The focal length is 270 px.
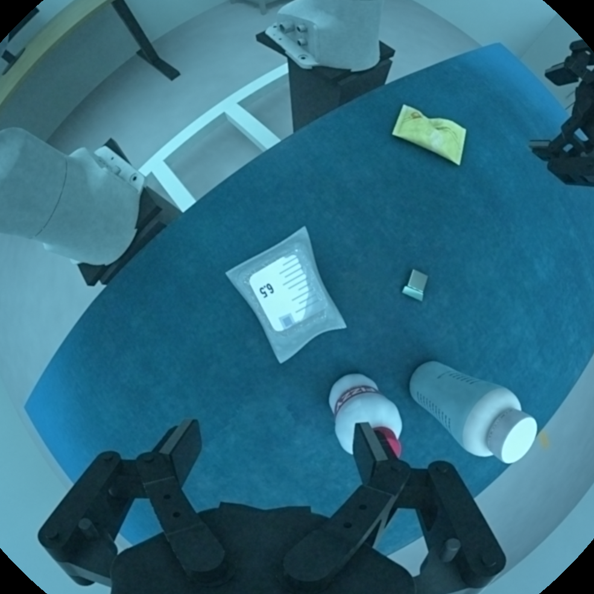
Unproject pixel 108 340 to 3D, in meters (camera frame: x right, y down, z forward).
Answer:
(-0.289, 0.067, 0.335)

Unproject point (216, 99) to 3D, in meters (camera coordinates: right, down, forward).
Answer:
(-0.419, -1.031, 1.083)

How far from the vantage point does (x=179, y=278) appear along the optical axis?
333 millimetres

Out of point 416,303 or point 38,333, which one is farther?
point 38,333

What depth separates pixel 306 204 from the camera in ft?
1.084

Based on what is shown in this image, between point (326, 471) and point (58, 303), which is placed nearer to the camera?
point (326, 471)

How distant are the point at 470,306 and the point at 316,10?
0.487m

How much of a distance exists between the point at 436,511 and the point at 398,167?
38.1 centimetres

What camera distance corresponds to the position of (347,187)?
329 millimetres

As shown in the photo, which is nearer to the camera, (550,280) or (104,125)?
(550,280)

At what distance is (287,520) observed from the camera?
63mm

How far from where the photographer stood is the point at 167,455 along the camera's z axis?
9.2cm

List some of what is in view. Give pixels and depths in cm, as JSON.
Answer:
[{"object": "translucent white packet", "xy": [300, 315], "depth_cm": 29.2}, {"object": "yellow snack bag", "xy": [413, 129], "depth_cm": 30.7}]

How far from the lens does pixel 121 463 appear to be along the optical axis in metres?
0.079

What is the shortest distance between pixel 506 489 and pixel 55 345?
2867 mm

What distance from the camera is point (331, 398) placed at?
0.295 meters

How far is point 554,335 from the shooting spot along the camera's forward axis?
0.313 m

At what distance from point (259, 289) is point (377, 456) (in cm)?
22.6
